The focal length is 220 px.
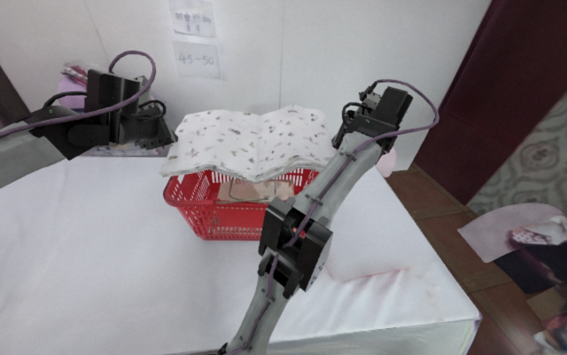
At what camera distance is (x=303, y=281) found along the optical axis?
296 mm

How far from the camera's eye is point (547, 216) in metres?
1.484

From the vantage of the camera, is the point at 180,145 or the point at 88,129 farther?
the point at 180,145

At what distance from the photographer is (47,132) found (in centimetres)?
31.0

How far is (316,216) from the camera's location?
27.9 cm

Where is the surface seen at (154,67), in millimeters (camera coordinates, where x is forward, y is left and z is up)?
(379, 226, 193)

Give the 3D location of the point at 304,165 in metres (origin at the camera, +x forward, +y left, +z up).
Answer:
(0.529, -0.051, 0.029)

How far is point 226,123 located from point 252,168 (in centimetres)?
18.2

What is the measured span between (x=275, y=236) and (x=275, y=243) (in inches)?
0.53

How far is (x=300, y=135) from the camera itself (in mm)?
612

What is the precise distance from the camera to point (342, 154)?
0.338 metres

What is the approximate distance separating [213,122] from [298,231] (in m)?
0.504

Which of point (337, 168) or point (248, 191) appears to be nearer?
point (337, 168)

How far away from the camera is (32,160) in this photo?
0.309m

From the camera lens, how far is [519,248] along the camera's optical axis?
4.939 feet

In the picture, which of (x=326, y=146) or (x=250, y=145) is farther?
(x=250, y=145)

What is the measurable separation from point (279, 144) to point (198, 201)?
0.880 feet
